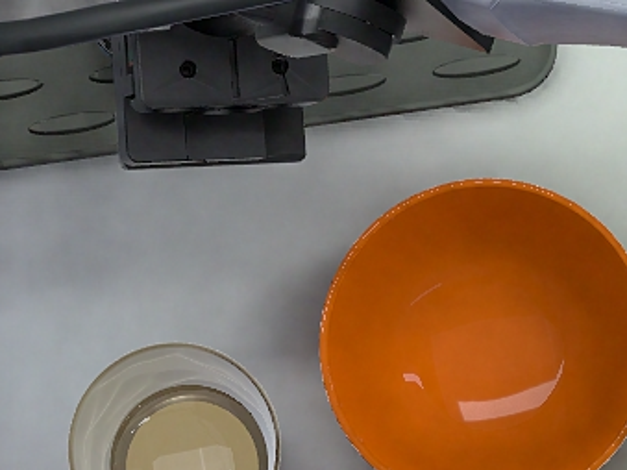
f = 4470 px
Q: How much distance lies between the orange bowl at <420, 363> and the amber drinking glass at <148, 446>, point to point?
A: approx. 0.10 m
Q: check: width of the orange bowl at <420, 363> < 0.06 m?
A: no
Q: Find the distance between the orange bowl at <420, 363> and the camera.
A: approx. 1.62 m
